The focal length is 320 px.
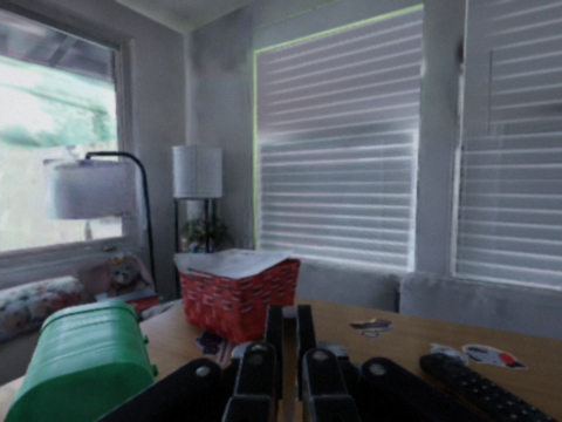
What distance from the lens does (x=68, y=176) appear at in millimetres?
1298

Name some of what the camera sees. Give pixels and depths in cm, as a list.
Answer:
- shelf lamp (198, 170): 187.5 cm
- stuffed animal (122, 273): 159.8 cm
- white paper (242, 265): 45.6 cm
- arc lamp (80, 198): 131.1 cm
- potted plant (199, 244): 200.2 cm
- black remote (492, 401): 26.4 cm

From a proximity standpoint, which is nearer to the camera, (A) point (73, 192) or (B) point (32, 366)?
(B) point (32, 366)

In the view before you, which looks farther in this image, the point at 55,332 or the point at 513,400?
the point at 513,400

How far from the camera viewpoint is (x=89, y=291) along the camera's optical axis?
5.197 ft

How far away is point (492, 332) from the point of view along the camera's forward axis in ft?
1.38

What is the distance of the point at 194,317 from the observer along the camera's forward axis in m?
0.44

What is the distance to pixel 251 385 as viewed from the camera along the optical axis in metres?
0.10

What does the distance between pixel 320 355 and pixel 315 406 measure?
0.03 m

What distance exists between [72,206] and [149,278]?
0.68 meters

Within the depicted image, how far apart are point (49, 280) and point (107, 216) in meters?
0.31

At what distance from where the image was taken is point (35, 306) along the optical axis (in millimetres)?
1144

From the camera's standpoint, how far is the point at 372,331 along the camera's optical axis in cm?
42.9

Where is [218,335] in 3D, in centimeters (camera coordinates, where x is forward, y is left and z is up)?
(41.8, 8.2, -16.4)

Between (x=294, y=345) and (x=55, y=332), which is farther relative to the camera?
(x=55, y=332)

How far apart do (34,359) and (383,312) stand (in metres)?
0.44

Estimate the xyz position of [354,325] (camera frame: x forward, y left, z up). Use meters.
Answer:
(0.448, -0.105, -0.163)

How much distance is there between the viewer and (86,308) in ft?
0.82
